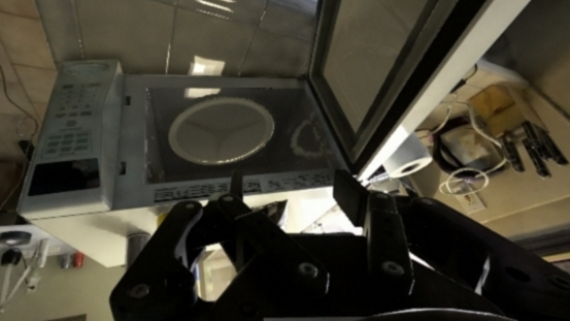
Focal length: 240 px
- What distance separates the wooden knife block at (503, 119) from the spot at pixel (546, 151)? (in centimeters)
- ~16.5 centimeters
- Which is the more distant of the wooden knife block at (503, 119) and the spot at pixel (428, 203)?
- I'd go with the wooden knife block at (503, 119).
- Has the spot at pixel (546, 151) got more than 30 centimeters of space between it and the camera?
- yep
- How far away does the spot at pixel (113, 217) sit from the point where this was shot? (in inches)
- About 12.3 inches from the camera.
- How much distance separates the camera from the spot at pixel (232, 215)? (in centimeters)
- Looks like 10.3 centimeters.
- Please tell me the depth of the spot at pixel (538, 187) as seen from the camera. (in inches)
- Roughly 37.9 inches.
